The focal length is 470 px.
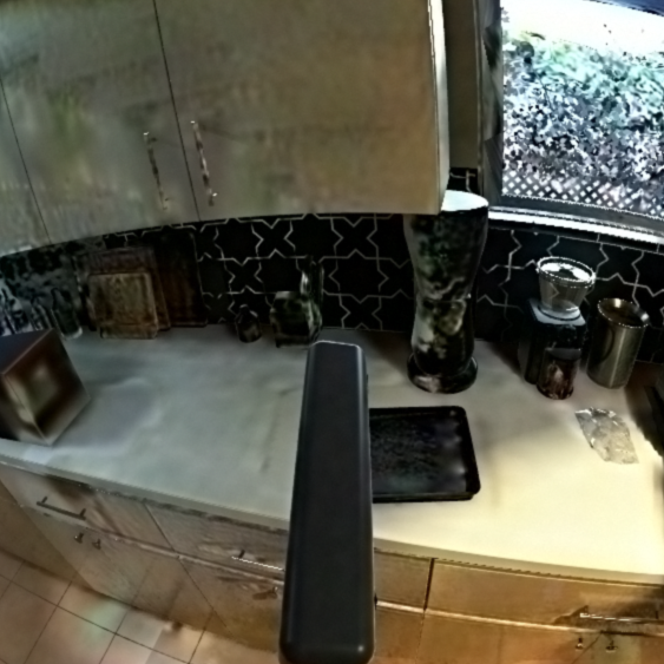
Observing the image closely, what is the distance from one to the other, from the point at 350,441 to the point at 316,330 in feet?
3.474

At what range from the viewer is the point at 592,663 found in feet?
2.570

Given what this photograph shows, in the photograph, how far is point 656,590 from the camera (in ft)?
1.941

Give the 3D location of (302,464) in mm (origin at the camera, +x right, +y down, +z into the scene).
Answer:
(-12, 54, 184)

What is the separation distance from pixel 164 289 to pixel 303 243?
47.2cm

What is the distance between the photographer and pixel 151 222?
0.878 metres

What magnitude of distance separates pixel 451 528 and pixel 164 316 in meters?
1.059

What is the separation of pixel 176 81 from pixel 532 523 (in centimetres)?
97.5

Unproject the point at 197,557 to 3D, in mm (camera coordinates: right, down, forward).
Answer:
(-315, 509, 951)

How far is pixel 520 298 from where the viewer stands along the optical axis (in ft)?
3.589

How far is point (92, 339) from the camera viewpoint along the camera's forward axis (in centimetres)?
146.6

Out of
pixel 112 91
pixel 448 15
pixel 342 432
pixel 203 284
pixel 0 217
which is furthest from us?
pixel 203 284

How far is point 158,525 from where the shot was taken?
2.998 ft

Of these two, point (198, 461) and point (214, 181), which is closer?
point (214, 181)

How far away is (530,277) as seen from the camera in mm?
1058

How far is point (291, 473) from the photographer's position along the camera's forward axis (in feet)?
2.816

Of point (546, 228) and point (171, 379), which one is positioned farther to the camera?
point (171, 379)
